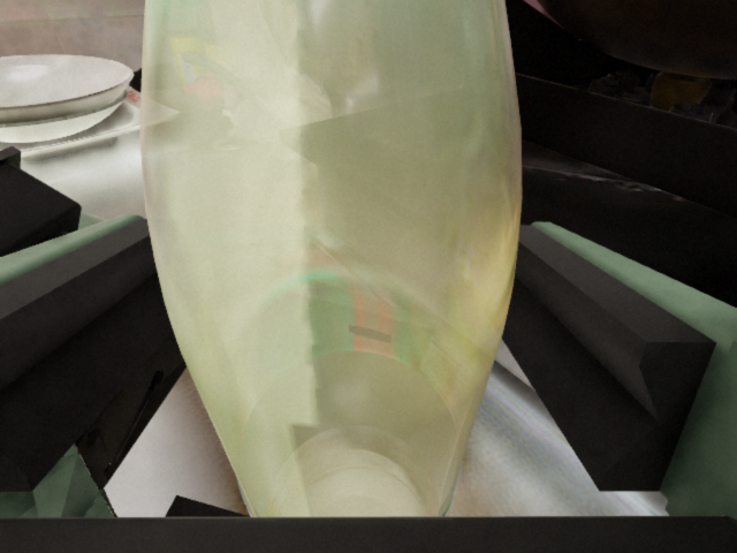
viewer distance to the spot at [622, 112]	24.8 cm
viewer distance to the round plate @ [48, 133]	46.6 cm
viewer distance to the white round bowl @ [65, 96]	57.3 cm
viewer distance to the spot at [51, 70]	58.1 cm
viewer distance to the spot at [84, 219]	13.0 cm
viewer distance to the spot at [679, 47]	22.2 cm
